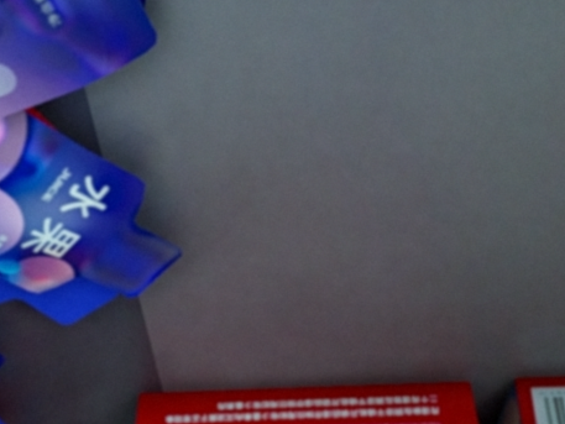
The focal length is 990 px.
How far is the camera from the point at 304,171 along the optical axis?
34.4cm

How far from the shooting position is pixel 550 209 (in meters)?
0.359

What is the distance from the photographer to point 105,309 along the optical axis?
39.7 centimetres

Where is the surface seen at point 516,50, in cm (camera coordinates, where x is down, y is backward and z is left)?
(-4.8, -31.0, -7.0)

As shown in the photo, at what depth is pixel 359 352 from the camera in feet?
1.374

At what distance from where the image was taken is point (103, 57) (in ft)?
0.951

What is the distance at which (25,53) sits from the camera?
279 millimetres

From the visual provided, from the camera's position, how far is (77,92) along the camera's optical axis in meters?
0.319

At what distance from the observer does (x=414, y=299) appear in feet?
1.293

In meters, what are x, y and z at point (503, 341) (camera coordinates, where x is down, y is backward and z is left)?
(0.054, -0.414, -0.091)

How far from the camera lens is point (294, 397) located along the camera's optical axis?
0.433m
